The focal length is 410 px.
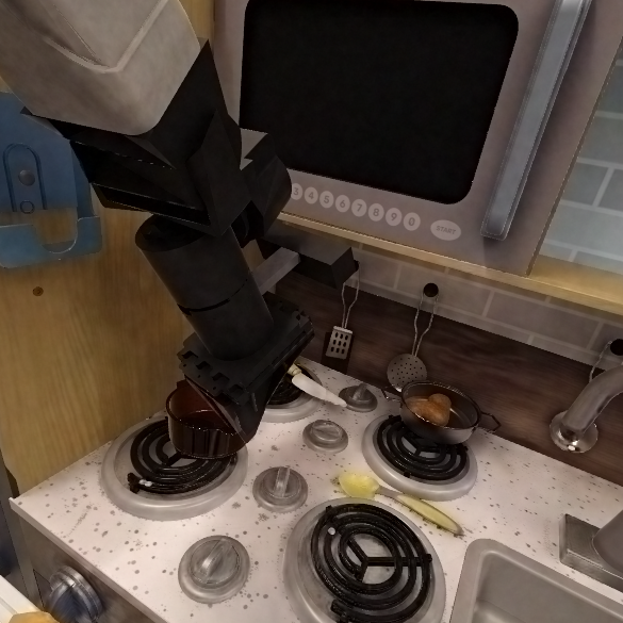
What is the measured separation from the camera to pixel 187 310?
28.5 centimetres

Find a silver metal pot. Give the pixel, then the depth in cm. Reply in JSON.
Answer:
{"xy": [468, 415], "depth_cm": 49.4}

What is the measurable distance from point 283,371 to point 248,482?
12.9 centimetres

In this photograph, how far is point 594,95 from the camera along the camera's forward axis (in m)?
0.26

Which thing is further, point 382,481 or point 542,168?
point 382,481

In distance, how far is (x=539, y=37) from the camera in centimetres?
27.0

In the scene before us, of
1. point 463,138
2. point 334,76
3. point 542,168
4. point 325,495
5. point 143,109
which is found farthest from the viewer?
point 325,495

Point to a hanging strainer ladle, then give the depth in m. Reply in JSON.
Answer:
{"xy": [398, 361], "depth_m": 0.542}

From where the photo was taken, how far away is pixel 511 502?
1.343ft

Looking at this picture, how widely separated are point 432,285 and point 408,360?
0.11m

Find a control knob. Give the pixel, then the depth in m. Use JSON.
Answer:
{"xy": [68, 610], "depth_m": 0.324}

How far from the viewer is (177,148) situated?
0.618 feet

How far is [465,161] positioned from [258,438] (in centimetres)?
34.0

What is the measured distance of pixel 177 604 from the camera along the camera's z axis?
0.28 metres

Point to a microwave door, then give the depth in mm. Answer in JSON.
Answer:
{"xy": [423, 103], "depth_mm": 320}

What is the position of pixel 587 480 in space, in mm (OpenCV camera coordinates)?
(327, 202, 455)

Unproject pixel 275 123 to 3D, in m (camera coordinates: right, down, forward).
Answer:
(-0.032, -0.169, 0.385)

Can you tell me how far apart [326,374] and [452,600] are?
0.33 m

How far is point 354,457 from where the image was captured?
44.1cm

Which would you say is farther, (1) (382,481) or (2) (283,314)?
(1) (382,481)

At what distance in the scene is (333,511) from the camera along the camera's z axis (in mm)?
348
